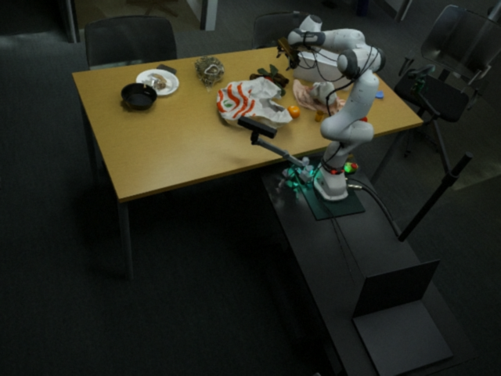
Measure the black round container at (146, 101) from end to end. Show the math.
Real size ≈ 17.7 cm
Edges: (122, 96), (157, 96)
Size in the image = 157 - 122 = 35 px
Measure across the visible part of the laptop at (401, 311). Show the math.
Real size ≈ 41.2 cm
Edges: (391, 270), (415, 370)
Size in the image = √((415 - 391)² + (370 - 270)²) = 103 px
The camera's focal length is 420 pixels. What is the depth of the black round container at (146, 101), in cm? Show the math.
Distance = focal length × real size / size in the image = 420 × 17.7 / 35 = 212.4 cm
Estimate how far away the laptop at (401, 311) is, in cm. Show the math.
Distance = focal length × real size / size in the image = 420 × 41.2 / 103 = 168.0 cm
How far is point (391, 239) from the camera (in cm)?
210.3
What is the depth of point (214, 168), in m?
2.027
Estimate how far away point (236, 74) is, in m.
2.534
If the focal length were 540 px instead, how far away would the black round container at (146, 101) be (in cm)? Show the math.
Distance = focal length × real size / size in the image = 540 × 17.7 / 35 = 273.1 cm
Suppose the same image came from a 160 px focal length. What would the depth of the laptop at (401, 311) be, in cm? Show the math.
Distance = focal length × real size / size in the image = 160 × 41.2 / 103 = 64.0 cm
